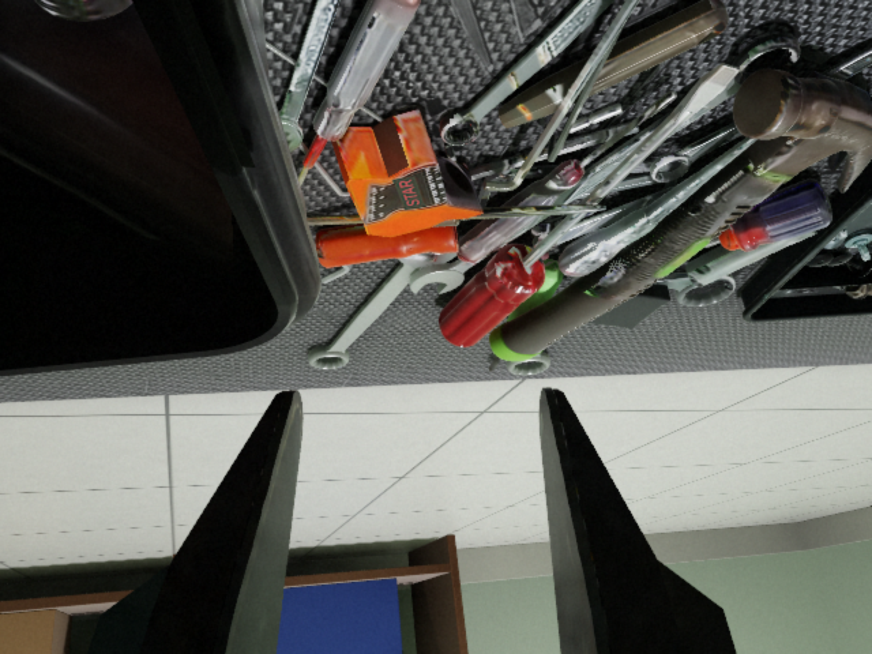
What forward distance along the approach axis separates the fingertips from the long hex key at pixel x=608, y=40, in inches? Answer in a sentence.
Depth-wise, along the approach, the long hex key at pixel x=608, y=40 lies in front of the fingers by 6.8 inches.

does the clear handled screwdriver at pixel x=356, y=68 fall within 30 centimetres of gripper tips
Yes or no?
yes

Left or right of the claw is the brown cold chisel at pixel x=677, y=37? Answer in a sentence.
The brown cold chisel at pixel x=677, y=37 is positioned to the gripper's right.

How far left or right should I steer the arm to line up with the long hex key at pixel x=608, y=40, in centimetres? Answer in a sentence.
Relative to the jaws, the side-to-side position of the long hex key at pixel x=608, y=40 is 6.0 centimetres right.

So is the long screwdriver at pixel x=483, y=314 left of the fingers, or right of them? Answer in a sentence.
The side of the gripper that the long screwdriver at pixel x=483, y=314 is on is the right.

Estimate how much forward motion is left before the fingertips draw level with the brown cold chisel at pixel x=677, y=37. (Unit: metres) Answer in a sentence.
The approach depth from the fingertips to the brown cold chisel at pixel x=677, y=37 is about 0.183 metres.

